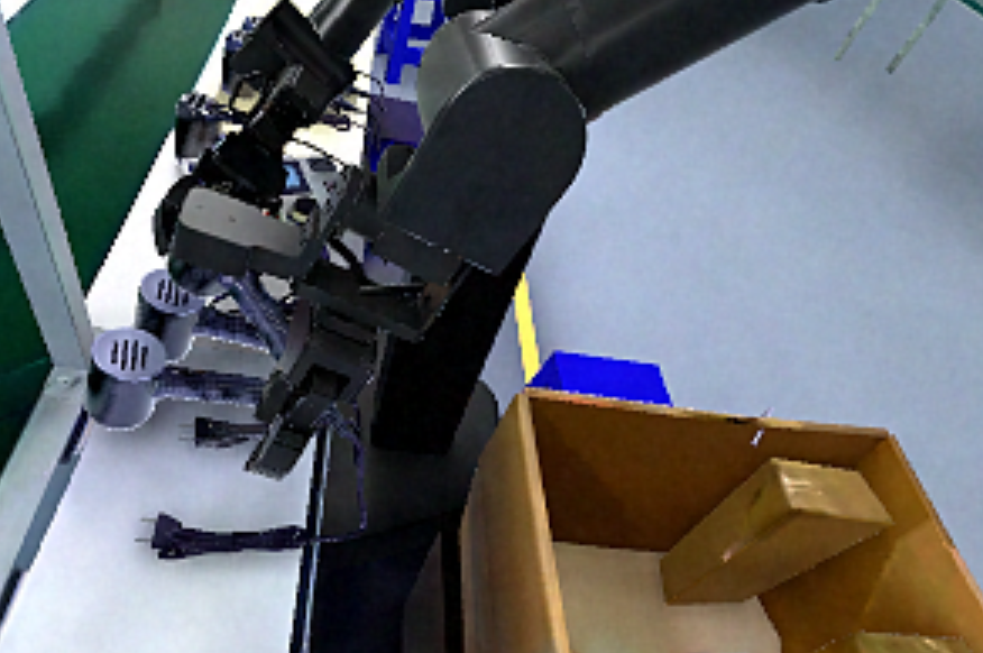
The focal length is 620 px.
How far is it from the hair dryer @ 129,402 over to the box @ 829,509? About 0.857 m.
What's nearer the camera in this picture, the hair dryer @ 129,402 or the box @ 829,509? The hair dryer.
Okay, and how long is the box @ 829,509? About 0.342 m.
